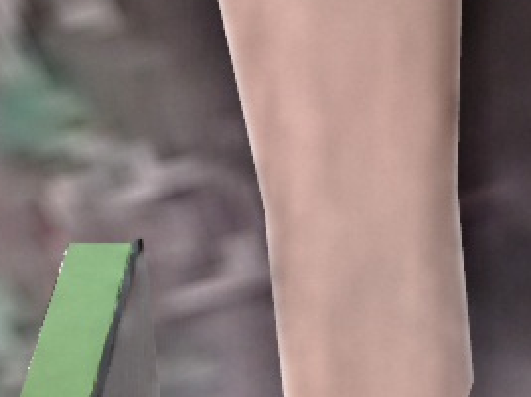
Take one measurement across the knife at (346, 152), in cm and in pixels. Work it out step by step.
Physical span ≈ 2.4 cm
Edges: (253, 155), (457, 150)
Apparent span = sqrt((457 - 253)^2 + (155 - 150)^2) = 204 px
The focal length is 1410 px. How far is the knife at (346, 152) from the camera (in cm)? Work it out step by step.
Distance from the camera = focal length * physical span / apparent span = 1410 * 2.4 / 204 = 16.6 cm
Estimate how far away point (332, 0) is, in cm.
14.8
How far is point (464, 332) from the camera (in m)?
0.18
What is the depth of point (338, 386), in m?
0.18
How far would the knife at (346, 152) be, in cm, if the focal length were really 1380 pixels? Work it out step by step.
Distance from the camera = focal length * physical span / apparent span = 1380 * 2.4 / 204 = 16.2 cm
